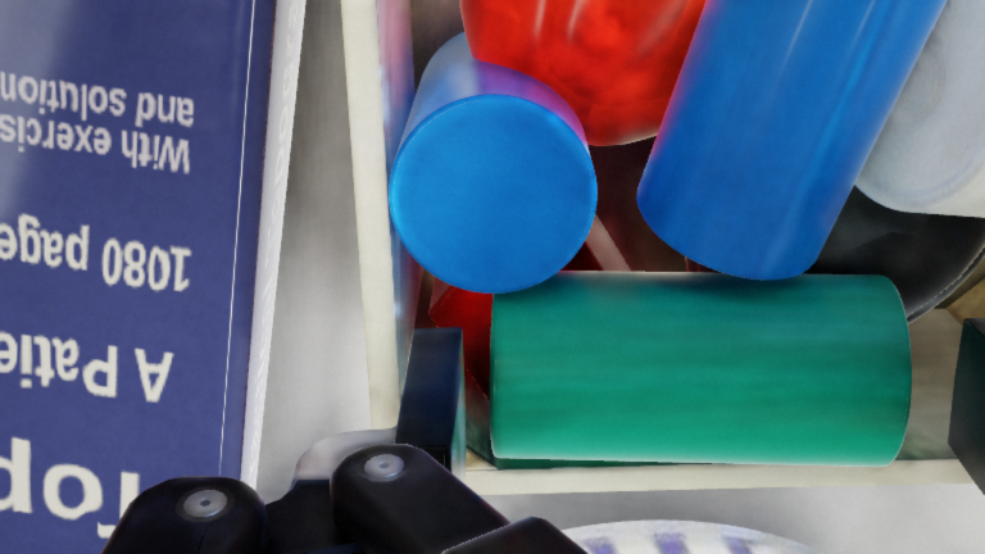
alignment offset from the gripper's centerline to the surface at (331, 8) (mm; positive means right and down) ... (-63, -45)
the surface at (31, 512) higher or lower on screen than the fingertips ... lower
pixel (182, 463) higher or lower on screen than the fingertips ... lower
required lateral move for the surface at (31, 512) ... left
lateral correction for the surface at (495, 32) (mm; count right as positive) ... -32
